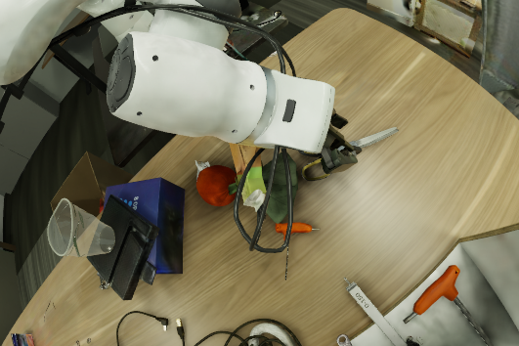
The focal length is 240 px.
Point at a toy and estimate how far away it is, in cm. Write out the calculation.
Location: (216, 184)
Endpoints: (216, 165), (216, 206)
Apparent size = 206 - 165 = 41 px
True size ~ 7.1 cm
Distance = focal length * true size / apparent size = 240 * 7.1 / 41 = 41.6 cm
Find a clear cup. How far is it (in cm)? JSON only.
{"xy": [92, 236], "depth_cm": 33.7}
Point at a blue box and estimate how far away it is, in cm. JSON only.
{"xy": [152, 194], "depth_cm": 41.6}
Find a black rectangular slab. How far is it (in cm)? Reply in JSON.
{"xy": [137, 251], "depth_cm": 35.6}
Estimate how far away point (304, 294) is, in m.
0.341
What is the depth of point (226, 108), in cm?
19.6
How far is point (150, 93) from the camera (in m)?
0.159
